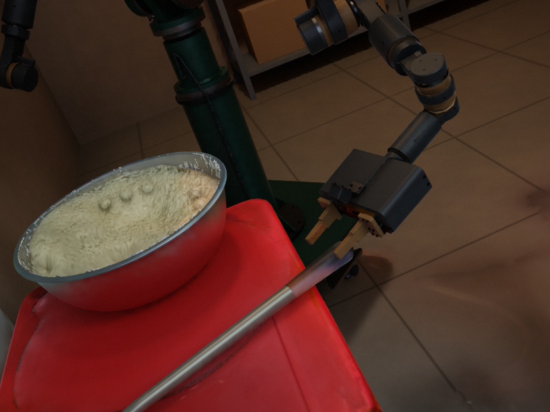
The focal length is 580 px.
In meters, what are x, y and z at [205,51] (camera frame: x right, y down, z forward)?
(-0.155, -0.347, 1.296)

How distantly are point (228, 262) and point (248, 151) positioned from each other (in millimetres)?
530

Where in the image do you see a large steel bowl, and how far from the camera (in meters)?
(144,282), 0.822 meters

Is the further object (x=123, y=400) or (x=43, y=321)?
(x=43, y=321)

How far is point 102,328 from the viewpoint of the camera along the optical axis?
0.887m

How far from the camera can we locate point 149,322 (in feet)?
2.835

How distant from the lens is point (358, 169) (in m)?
0.844

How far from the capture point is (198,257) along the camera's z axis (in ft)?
2.838

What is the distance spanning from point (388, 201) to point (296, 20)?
454 millimetres

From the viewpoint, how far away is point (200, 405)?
2.268 feet

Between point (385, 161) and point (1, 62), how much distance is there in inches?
42.58

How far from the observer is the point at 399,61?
0.907 metres

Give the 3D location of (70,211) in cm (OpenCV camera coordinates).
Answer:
(-35.6, 0.9, 101.6)

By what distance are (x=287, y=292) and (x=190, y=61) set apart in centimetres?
70.2

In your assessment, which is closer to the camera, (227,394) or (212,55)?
(227,394)

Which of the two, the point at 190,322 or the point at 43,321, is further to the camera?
the point at 43,321

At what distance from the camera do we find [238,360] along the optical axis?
2.411ft

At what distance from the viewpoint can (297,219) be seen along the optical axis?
1.549 meters

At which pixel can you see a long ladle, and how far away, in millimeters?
(230, 336), 742 millimeters
